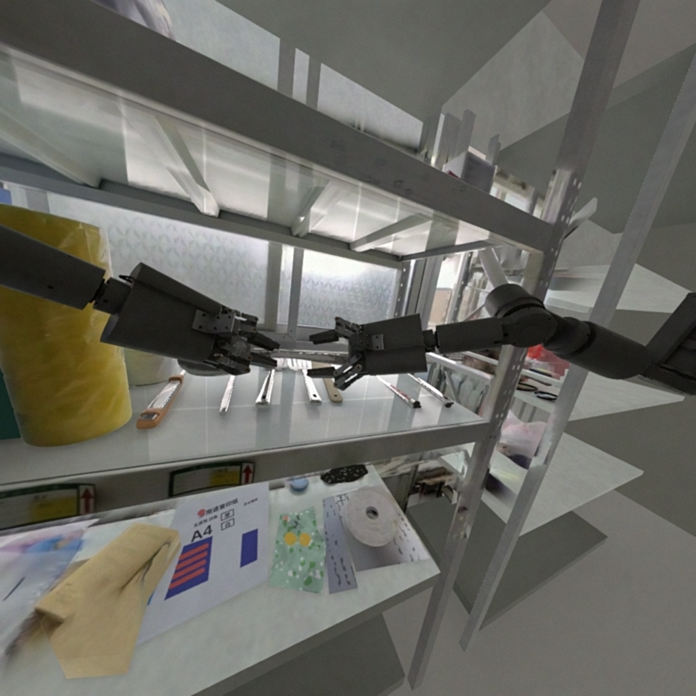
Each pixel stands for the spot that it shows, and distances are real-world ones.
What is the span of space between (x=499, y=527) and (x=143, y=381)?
184.5 cm

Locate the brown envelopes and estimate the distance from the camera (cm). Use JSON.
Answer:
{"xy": [98, 614], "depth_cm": 40.2}

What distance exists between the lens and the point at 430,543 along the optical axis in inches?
44.40

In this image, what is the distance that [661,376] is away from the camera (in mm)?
323

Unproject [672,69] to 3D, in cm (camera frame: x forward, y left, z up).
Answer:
(51.4, -77.5, 66.5)

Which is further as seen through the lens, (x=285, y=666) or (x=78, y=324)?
(x=285, y=666)

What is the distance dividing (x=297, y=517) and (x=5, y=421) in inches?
26.16

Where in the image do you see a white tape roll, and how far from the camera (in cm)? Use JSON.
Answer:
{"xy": [380, 509], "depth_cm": 72.9}

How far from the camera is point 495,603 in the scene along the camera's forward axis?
0.93m

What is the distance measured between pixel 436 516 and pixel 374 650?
26.86 inches

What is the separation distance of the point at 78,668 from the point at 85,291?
2.131 feet

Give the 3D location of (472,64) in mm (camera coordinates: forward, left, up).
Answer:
(549, -317, 724)

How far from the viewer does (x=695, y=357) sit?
0.31m

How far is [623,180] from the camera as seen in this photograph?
87.5cm

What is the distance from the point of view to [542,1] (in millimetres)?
425

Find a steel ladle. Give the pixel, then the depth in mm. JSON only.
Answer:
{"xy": [163, 398], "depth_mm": 363}

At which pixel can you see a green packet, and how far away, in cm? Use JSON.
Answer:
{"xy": [299, 556], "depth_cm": 58.2}

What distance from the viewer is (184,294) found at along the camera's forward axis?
27.1cm

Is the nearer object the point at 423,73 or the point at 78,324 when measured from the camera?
the point at 78,324

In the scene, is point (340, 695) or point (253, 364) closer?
point (253, 364)

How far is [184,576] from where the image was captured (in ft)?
1.67
